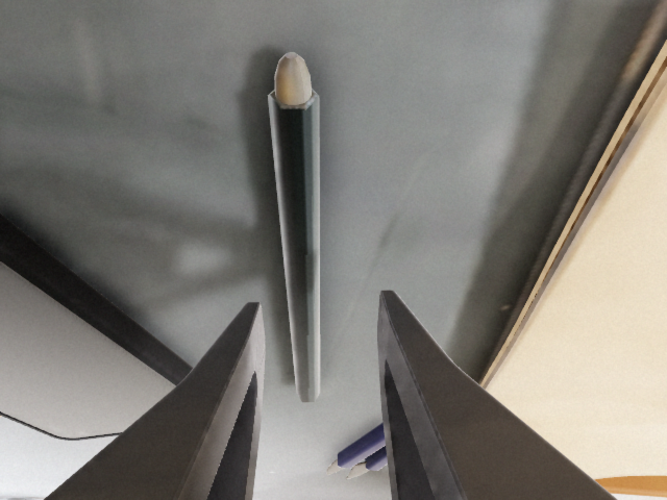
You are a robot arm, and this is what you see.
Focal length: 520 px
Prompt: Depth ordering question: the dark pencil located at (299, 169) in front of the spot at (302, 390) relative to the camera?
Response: Yes

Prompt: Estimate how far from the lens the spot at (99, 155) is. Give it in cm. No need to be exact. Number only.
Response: 11

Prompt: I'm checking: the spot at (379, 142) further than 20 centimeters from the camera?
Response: No

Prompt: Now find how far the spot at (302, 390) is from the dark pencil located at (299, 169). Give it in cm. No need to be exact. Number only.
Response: 11

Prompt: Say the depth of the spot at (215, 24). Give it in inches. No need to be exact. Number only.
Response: 3

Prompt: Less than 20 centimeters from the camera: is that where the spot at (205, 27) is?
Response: Yes

